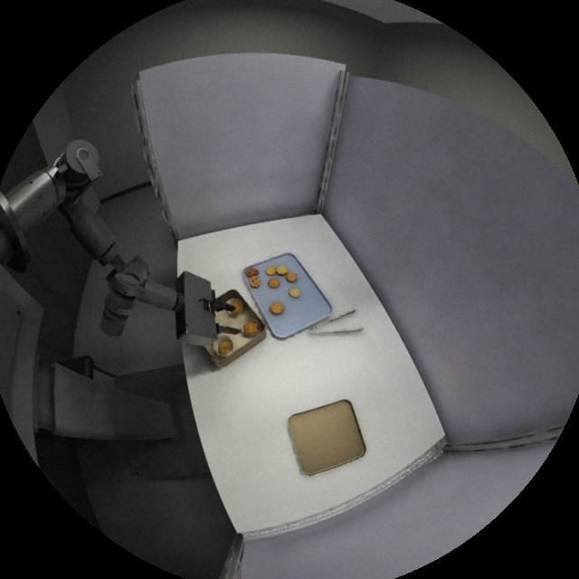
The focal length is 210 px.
In this picture, how far from the camera is the brown square tray at x=324, y=431 in mm?
Answer:
483 millimeters
Depth of the blue tray at x=297, y=311 from the viewer in mm?
Answer:
688 millimeters
Tell me the distance from the viewpoint to point x=345, y=185. Use mm.
Answer:
779 millimeters
Camera distance of point x=424, y=378 in mm?
Answer:
576 millimeters
Give the depth of point x=375, y=229 relative to the camera. Use mm.
Answer:
687 millimeters
